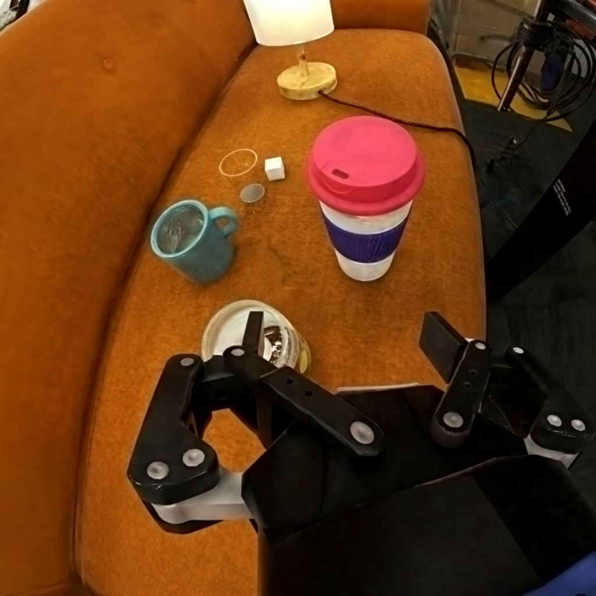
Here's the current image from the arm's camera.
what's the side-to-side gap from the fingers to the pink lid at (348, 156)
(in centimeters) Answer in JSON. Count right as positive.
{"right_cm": 1.5}
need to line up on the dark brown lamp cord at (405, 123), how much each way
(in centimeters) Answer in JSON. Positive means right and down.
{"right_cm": 16.4, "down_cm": -17.8}
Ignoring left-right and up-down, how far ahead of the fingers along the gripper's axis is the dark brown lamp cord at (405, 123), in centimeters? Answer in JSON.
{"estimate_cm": 35.4}
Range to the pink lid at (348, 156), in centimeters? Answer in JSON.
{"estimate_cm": 20.9}
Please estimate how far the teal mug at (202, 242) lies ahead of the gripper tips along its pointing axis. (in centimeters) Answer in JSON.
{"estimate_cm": 18.4}
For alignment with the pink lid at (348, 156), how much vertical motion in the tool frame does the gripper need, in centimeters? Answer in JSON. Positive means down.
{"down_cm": -9.1}
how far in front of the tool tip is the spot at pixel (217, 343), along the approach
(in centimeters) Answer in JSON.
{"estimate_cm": 10.8}
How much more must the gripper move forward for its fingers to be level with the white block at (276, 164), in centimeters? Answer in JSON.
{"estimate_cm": 31.7}
